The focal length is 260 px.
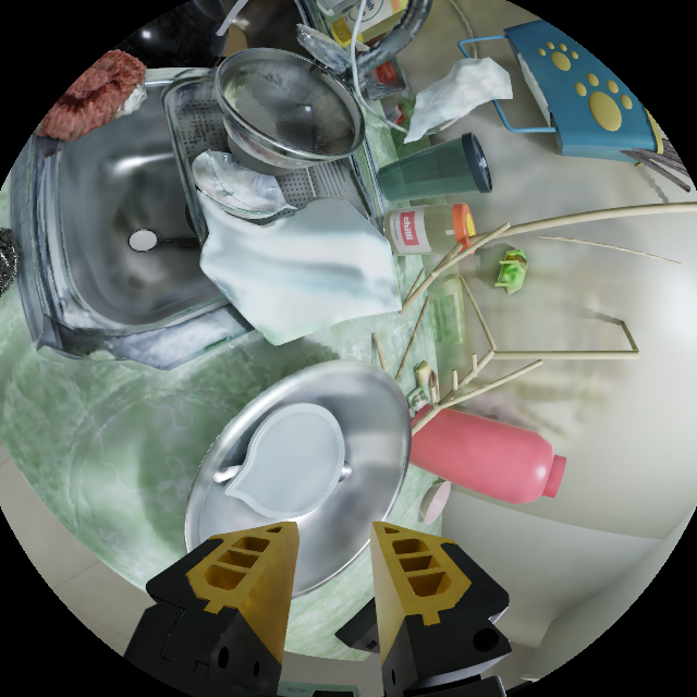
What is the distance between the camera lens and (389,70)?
0.806 ft

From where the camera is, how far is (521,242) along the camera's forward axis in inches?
11.89

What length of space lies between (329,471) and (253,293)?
0.701 ft

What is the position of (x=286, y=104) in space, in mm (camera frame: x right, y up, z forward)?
(-81, 322, 234)

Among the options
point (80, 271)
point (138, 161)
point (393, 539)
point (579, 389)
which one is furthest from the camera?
point (579, 389)

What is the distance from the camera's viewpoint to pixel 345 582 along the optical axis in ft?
1.25

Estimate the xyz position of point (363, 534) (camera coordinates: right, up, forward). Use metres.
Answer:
(0.018, -0.230, 0.270)

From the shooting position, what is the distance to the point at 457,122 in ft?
0.89

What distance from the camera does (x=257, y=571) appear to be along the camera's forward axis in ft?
0.17

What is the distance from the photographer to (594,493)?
1.030 ft

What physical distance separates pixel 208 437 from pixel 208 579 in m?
0.19

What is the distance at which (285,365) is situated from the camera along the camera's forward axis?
26.4 cm

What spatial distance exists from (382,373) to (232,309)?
14.6cm

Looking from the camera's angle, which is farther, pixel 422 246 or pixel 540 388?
pixel 540 388

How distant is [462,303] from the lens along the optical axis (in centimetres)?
41.4

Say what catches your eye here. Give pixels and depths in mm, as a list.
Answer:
- white sheet [285, 268]: 230 mm
- red flask [517, 457]: 303 mm
- dark green container [442, 160]: 244 mm
- chrome tap lever [328, 60]: 168 mm
- blue holder [566, 144]: 148 mm

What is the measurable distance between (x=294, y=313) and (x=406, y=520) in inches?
21.51

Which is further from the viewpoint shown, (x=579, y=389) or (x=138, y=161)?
(x=579, y=389)
